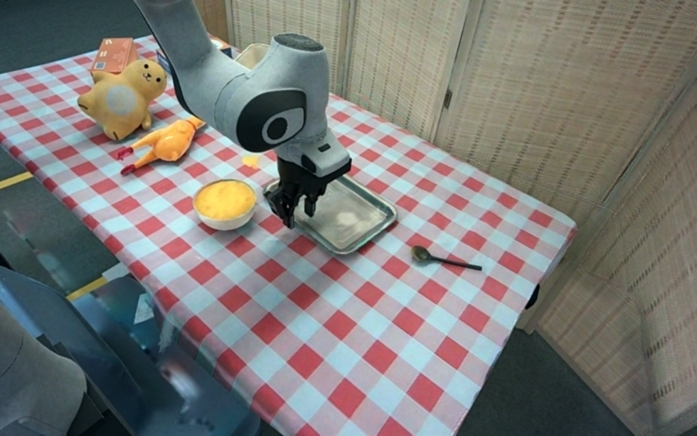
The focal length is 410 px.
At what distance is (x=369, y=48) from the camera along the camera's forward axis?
122.7 cm

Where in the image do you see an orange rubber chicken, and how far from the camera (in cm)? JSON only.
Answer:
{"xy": [178, 132], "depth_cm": 90.2}

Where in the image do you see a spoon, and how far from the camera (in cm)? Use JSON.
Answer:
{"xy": [423, 256], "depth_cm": 78.0}

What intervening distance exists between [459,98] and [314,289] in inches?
23.59

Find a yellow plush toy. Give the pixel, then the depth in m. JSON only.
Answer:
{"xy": [137, 81], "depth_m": 0.929}

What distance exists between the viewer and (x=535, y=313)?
4.852 ft

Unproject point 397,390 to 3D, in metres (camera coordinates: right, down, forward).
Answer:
(0.071, 0.248, 0.597)

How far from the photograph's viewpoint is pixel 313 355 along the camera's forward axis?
623mm

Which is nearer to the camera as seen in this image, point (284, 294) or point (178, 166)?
point (284, 294)

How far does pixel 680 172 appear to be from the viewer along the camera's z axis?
95.5cm

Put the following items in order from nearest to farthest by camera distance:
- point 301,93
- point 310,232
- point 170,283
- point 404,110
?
point 301,93 < point 170,283 < point 310,232 < point 404,110

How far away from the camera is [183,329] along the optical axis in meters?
0.65

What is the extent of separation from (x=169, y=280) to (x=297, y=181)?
27.0cm

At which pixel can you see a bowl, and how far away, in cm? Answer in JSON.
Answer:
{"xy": [227, 225], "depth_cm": 74.4}

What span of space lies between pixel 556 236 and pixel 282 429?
2.104 feet

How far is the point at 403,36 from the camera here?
1.07m

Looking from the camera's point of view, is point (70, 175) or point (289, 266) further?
point (70, 175)

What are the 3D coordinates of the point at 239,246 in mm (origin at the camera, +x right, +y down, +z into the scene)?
(-200, 53, 761)

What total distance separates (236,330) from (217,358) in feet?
0.16

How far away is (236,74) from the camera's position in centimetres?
53.6

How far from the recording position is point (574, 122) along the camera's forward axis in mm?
993
